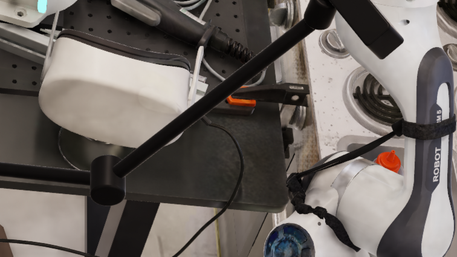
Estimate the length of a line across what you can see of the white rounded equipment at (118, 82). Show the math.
Real size ≈ 12.0 cm
Edges: (104, 142), (128, 45)
Size in pixels = √((128 − 104)² + (142 − 45)²) = 100 px
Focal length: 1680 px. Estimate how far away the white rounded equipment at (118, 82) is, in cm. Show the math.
Depth = focal length × real size ÷ size in pixels = 1680 × 12.0 ÷ 100 = 201.6 cm
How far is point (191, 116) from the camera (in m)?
1.717
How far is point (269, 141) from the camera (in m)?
2.150
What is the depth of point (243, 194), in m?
2.085
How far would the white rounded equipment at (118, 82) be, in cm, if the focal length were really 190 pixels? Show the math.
Depth = focal length × real size ÷ size in pixels = 190 × 12.0 ÷ 100 = 22.8 cm
